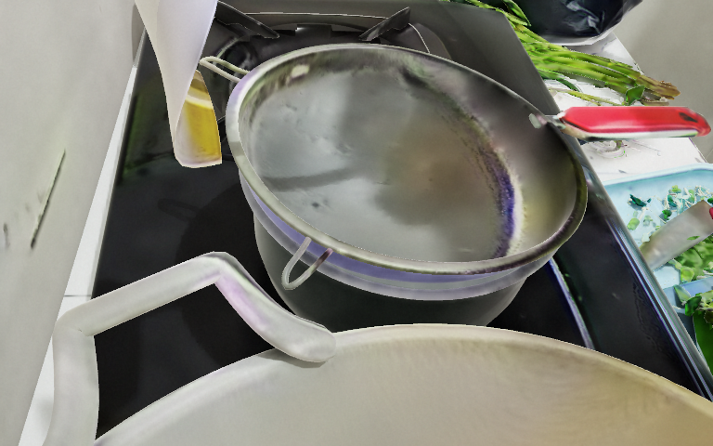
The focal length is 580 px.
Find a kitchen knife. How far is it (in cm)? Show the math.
Position in the image: (672, 247)
Edges: (669, 220), (688, 248)
Size in pixels = √((688 − 669)² + (248 − 220)²) = 34 px
Actual size ≈ 3.2 cm
Depth = focal length × actual size ÷ size in pixels = 580 × 3.2 ÷ 34 = 54.6 cm
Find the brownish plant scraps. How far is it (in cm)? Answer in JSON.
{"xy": [619, 143], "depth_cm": 62.4}
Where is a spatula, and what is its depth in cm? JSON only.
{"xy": [192, 23], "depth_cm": 15.4}
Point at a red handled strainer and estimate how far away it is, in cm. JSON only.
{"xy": [460, 159], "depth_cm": 31.2}
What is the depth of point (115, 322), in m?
0.15
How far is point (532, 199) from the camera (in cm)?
28.5
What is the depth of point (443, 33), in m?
0.51
